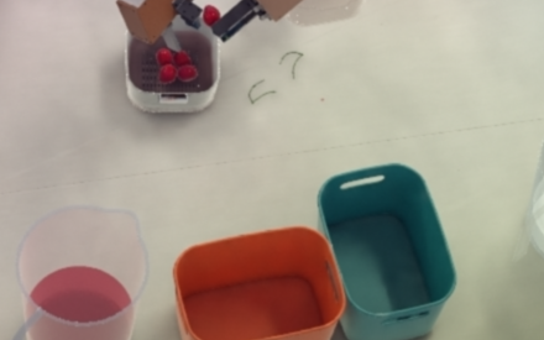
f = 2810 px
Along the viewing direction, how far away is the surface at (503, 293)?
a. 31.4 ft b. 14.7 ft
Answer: b. 14.7 ft
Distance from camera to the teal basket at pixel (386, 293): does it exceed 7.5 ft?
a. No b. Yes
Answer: b. Yes
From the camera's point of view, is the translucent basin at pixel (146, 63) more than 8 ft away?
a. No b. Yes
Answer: b. Yes
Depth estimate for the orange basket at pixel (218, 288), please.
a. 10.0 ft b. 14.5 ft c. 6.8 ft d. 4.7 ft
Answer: b. 14.5 ft
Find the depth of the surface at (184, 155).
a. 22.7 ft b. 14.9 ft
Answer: b. 14.9 ft
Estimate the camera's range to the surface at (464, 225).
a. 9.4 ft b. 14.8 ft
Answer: b. 14.8 ft
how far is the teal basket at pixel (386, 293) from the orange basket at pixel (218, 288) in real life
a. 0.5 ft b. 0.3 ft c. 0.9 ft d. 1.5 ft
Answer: c. 0.9 ft
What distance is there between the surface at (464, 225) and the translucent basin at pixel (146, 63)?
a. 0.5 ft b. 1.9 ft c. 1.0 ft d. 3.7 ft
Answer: b. 1.9 ft
